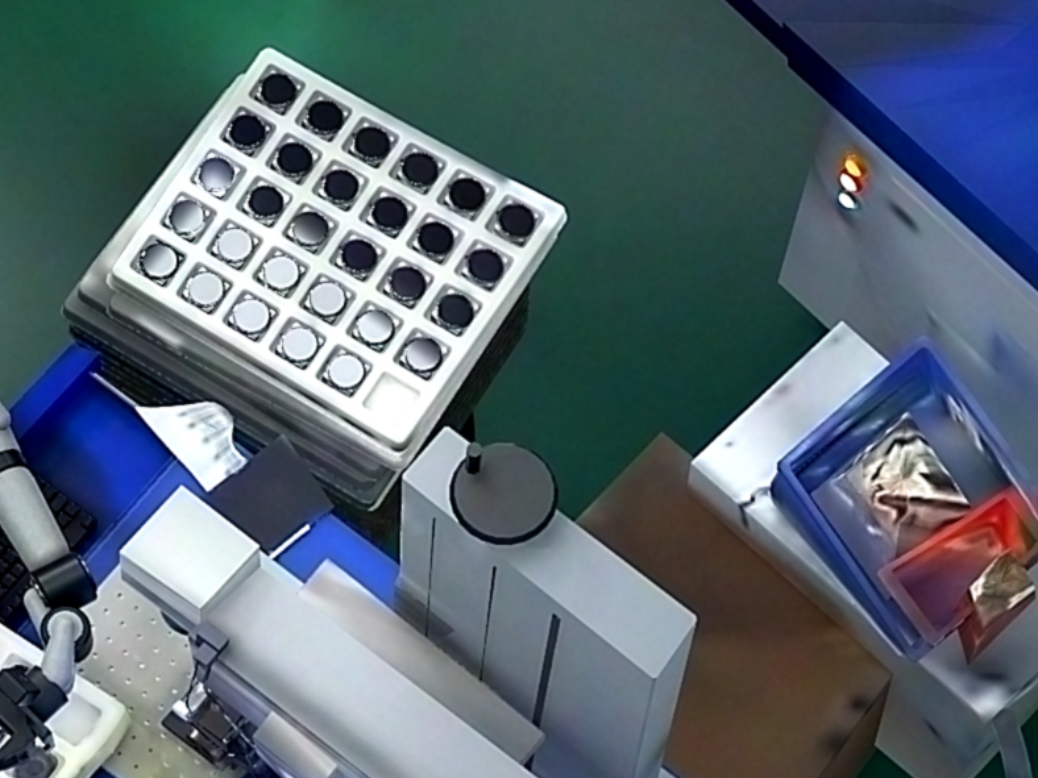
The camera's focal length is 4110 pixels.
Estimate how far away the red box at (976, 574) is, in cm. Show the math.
True span ≈ 15.2 cm
Endpoints: (944, 529), (1011, 621)
Span in the image = √((1011 - 944)² + (621 - 529)²) = 114 px
Depth = focal length · true span / span in the image = 4110 · 15.2 / 114 = 548.0 cm
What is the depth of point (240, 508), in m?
4.976
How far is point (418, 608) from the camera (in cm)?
448.0
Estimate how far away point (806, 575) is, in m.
5.354
